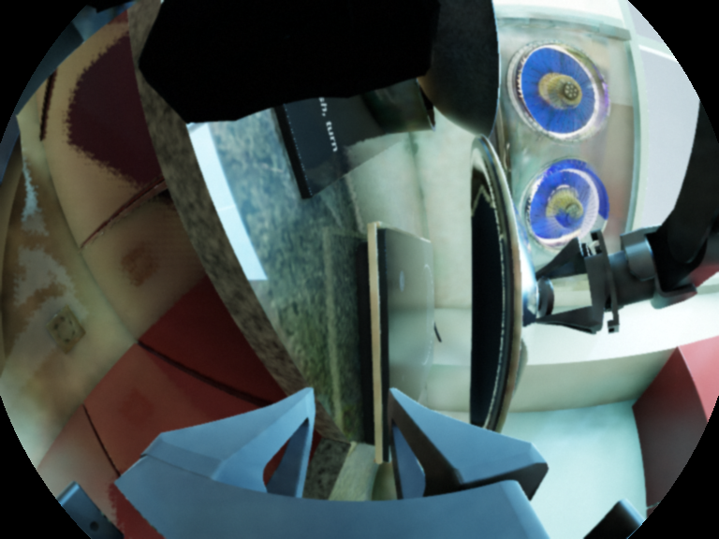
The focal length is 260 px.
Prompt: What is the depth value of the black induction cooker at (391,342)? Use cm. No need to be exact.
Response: approximately 25 cm

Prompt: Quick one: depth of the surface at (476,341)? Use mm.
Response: approximately 395 mm

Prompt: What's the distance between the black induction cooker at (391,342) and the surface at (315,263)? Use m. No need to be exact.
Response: approximately 0.12 m

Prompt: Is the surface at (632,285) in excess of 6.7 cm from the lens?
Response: yep

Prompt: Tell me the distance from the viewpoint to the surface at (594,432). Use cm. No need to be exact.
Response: approximately 49 cm

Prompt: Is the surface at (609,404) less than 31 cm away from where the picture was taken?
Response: nope

